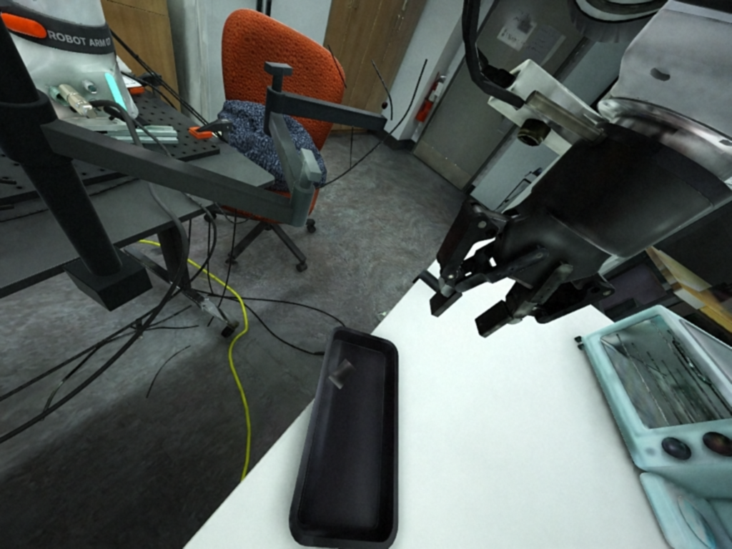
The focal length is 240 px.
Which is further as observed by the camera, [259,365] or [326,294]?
[326,294]

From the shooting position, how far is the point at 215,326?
1.069 m

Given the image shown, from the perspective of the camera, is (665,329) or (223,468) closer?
(665,329)

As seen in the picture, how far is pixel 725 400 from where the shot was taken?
1.826ft

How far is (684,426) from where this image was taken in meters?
0.442

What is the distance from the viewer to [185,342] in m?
0.986

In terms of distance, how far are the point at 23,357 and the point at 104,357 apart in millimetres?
196

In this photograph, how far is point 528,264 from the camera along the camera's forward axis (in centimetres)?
17.6

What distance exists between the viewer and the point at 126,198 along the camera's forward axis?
1.394 feet

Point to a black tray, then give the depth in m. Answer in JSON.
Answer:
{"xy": [348, 441], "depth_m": 0.314}

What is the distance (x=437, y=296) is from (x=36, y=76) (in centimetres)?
67.1

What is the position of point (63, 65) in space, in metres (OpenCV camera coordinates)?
(-0.480, -0.332, 0.384)

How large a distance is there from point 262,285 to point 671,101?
1.371 metres

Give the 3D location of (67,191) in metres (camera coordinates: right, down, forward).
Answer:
(-0.298, -0.083, 0.241)

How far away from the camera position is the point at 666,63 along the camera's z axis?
0.082 m

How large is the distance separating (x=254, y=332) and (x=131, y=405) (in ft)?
1.459

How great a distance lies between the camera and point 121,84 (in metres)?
0.457

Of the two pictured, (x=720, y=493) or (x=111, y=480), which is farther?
(x=111, y=480)
